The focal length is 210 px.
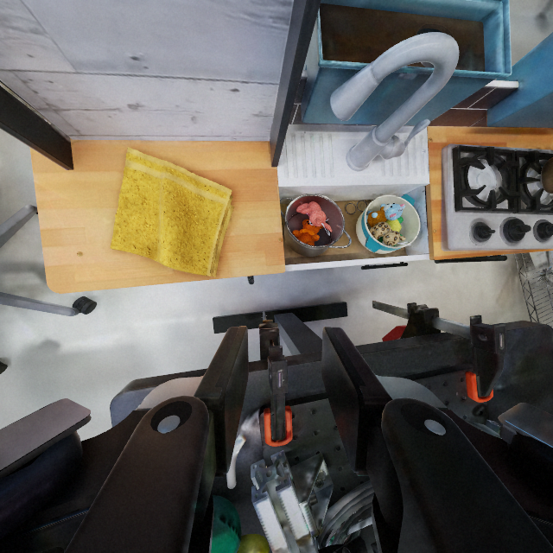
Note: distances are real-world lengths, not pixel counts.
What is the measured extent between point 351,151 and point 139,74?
0.34m

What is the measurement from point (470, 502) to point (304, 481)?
27.6 cm

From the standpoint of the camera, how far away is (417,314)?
34.6 cm

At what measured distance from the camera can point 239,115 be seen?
1.060 feet

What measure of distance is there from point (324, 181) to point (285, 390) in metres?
0.37

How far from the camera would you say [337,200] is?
515 millimetres

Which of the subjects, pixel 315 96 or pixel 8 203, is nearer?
pixel 315 96

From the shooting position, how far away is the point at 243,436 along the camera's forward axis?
242 millimetres

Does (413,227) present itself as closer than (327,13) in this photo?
No

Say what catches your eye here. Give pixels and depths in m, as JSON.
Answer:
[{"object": "pink plushie", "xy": [314, 213], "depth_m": 0.436}, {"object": "blue orange plushie", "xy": [394, 210], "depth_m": 0.450}, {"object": "yellow towel", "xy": [162, 226], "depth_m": 0.336}, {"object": "leopard plushie", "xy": [382, 231], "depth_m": 0.460}, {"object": "kitchen tap", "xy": [371, 76], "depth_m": 0.228}]

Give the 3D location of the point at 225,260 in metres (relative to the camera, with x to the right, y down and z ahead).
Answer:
(-0.094, -0.029, 0.386)

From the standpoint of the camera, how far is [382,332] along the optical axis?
107.0cm

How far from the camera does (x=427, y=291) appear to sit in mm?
1102

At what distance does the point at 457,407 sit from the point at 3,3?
2.062 ft

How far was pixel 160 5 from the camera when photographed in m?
0.19

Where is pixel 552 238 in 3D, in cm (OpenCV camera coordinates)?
(62.2, -8.7, 47.4)

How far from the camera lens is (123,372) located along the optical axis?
0.90m

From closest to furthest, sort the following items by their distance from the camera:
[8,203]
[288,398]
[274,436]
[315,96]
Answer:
[274,436] < [288,398] < [315,96] < [8,203]
